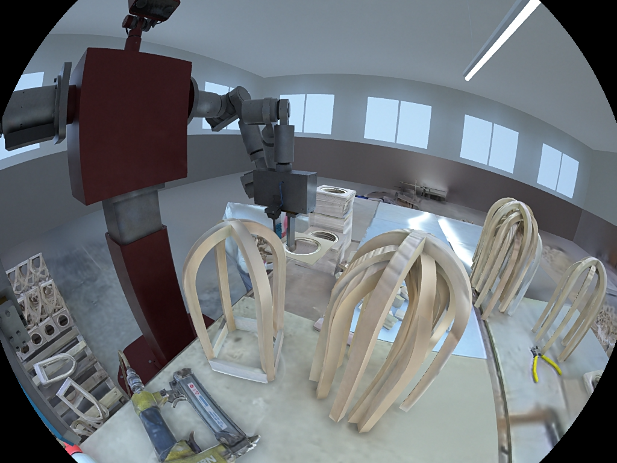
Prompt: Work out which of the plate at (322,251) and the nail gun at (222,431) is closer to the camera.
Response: The nail gun

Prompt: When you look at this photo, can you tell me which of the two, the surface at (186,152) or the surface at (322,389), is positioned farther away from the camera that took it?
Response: The surface at (186,152)

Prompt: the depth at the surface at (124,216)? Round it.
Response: Around 14 inches

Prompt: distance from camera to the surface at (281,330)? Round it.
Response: Around 15 inches

